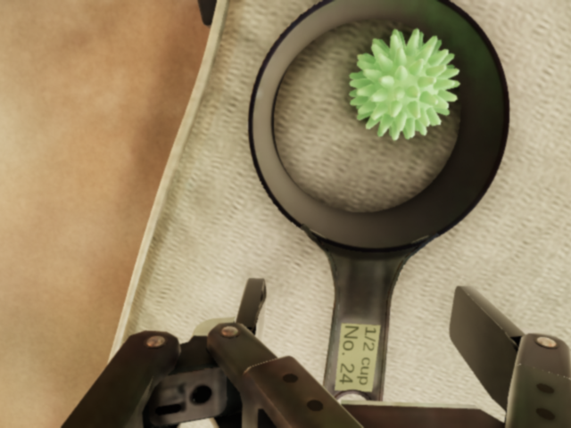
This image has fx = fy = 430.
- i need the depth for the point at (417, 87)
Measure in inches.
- About 5.7 in from the camera.
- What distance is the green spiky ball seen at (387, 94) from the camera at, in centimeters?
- It's about 14.9 cm away.
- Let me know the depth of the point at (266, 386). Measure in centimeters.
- About 8.7 cm from the camera.
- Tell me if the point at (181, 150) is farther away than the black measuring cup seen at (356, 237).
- yes
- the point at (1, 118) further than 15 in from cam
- yes
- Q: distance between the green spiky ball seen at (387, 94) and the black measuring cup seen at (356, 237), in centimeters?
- My estimate is 5.2 cm.
